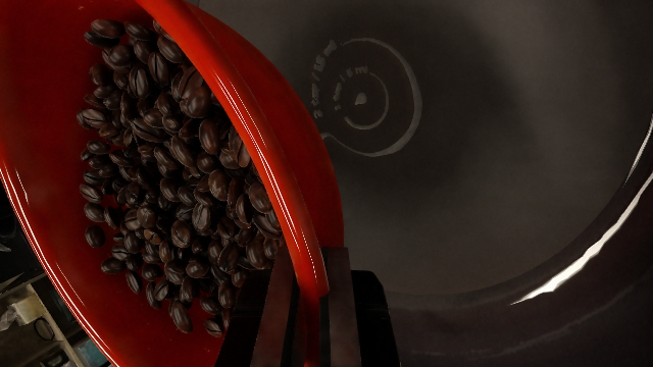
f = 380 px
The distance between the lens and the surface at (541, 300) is 17 centimeters.
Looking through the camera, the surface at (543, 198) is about 16 centimeters away.
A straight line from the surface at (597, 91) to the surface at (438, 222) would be 8 centimeters long.
